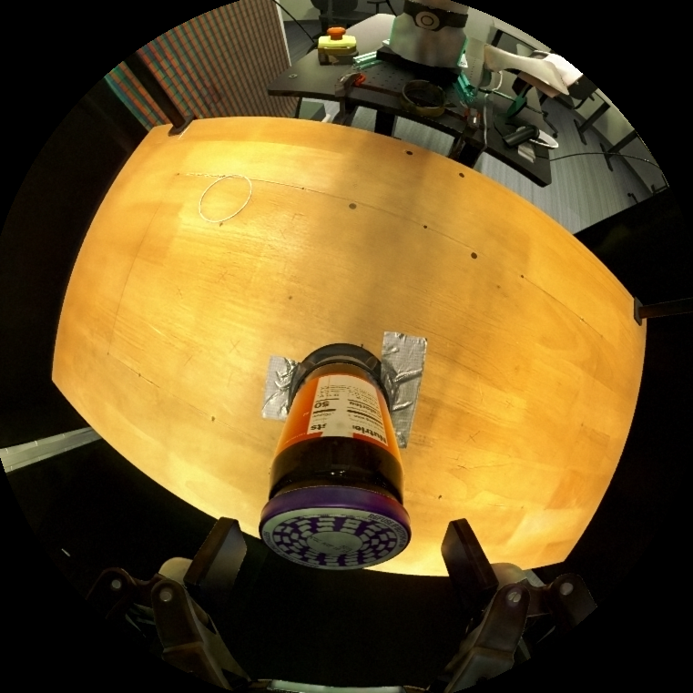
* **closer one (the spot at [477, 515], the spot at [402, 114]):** the spot at [477, 515]
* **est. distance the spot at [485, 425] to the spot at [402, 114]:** 51.5 cm
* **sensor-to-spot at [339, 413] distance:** 12.2 cm
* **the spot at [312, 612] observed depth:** 28.6 cm
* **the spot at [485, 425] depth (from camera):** 25.9 cm
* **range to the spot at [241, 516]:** 25.5 cm
